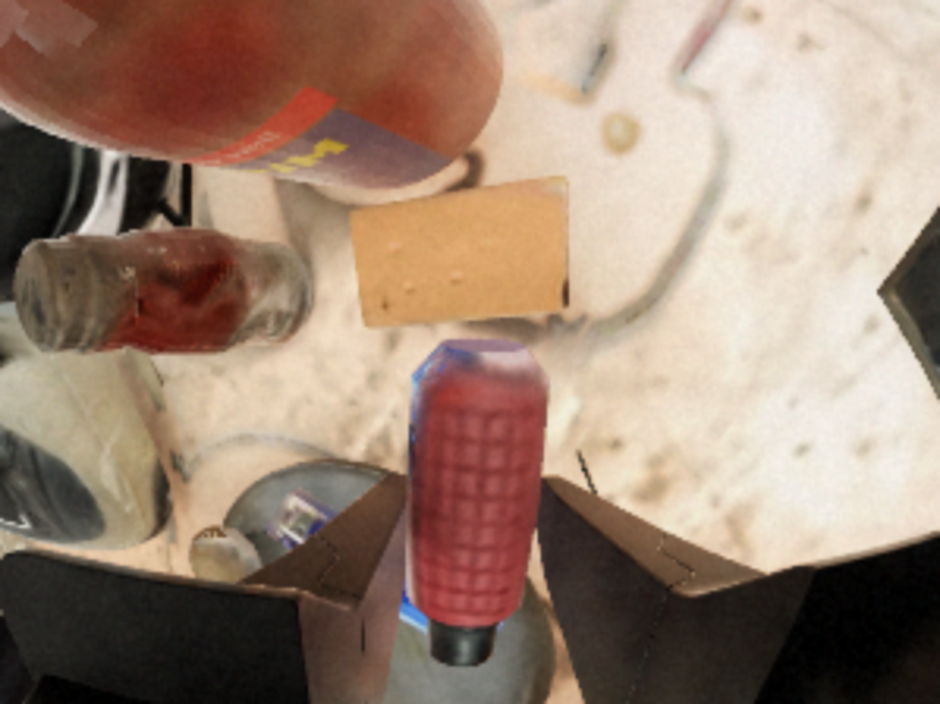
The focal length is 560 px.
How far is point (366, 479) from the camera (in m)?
0.167
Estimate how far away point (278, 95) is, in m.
0.074
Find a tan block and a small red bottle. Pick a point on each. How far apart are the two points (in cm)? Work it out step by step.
Tan block: at (507, 224), depth ~ 14.0 cm
Small red bottle: at (177, 297), depth ~ 12.3 cm
Offset in the image plane ~ 8.2 cm
Depth offset = 14.0 - 12.3 = 1.7 cm
Distance = sqrt(offset in the image plane**2 + depth offset**2) = sqrt(8.2**2 + 1.7**2) = 8.4 cm
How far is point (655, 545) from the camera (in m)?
0.070
